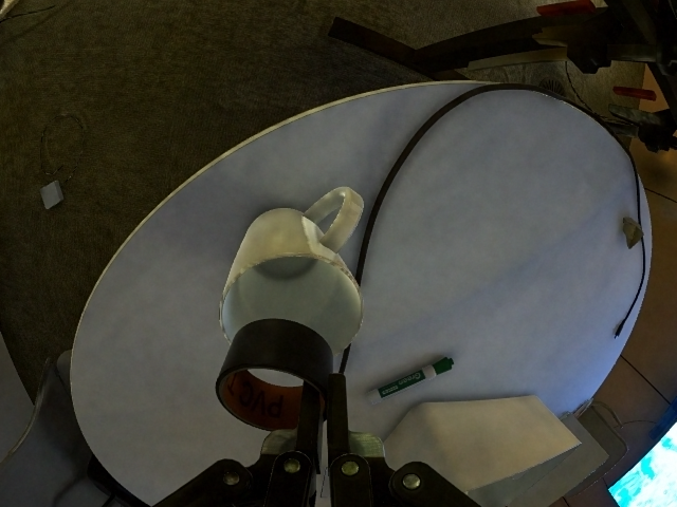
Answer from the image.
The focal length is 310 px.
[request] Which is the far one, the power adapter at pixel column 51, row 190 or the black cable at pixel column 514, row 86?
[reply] The power adapter, I'd say.
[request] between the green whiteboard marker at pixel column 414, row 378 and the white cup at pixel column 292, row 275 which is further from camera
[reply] The green whiteboard marker is the more distant one.
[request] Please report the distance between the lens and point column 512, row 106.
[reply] Around 244 mm.
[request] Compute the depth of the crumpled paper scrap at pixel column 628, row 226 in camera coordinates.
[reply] I'd say 353 mm.
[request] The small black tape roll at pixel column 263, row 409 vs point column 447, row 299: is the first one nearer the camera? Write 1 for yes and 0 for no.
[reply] 1
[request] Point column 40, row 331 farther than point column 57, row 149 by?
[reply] It's 244 mm deeper.
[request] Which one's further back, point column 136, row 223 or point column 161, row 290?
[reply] I think point column 136, row 223.
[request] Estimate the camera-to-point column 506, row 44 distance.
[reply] Somewhere near 431 mm.
